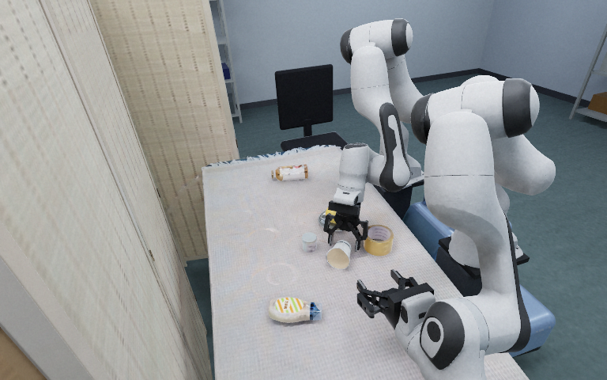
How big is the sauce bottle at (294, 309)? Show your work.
Physical span ≈ 11.9 cm
Edge pixels: (268, 309), (312, 309)
Span in the image = 312 − 268 = 44 px
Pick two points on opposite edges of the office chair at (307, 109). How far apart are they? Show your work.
Physical span ≈ 43.7 cm
Edge pixels: (278, 112), (333, 107)
Span in the image = √((333 − 278)² + (112 − 107)²) = 55 px
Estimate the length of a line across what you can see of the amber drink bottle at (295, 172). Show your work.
Physical span ≈ 14.3 cm
Edge pixels: (276, 174), (308, 171)
Span in the image = √((308 − 276)² + (174 − 171)²) = 32 px
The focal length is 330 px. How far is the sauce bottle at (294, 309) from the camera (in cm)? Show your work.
Distance from the camera = focal length × physical span / span in the image = 330 × 11.9 / 44 = 89.2 cm
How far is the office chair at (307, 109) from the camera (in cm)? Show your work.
Distance from the camera = focal length × physical span / span in the image = 330 × 43.7 / 55 = 262.2 cm
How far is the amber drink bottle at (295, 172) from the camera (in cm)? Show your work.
Distance from the camera = focal length × physical span / span in the image = 330 × 14.3 / 32 = 147.5 cm
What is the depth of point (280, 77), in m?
2.359
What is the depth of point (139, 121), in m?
1.611
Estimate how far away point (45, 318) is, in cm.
29.0
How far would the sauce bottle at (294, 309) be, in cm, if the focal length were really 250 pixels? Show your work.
Distance from the camera = focal length × physical span / span in the image = 250 × 11.9 / 44 = 67.6 cm
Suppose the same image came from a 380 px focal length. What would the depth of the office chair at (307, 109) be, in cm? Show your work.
Distance from the camera = focal length × physical span / span in the image = 380 × 43.7 / 55 = 301.9 cm
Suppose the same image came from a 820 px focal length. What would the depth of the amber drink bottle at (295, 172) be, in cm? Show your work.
Distance from the camera = focal length × physical span / span in the image = 820 × 14.3 / 32 = 366.4 cm
